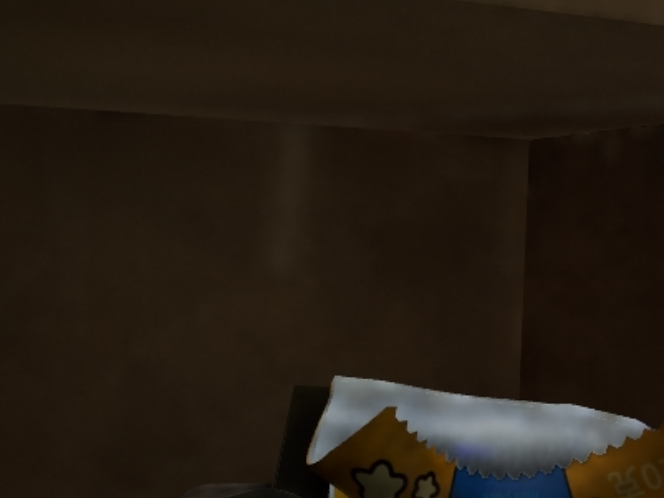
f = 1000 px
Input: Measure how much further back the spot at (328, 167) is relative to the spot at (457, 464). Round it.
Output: 35 cm
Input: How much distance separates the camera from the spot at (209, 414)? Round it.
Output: 48 cm
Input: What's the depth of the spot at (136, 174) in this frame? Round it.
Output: 47 cm
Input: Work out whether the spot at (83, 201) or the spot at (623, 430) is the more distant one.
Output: The spot at (83, 201)
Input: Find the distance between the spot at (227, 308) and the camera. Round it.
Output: 48 cm
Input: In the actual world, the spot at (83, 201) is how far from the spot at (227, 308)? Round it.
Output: 8 cm
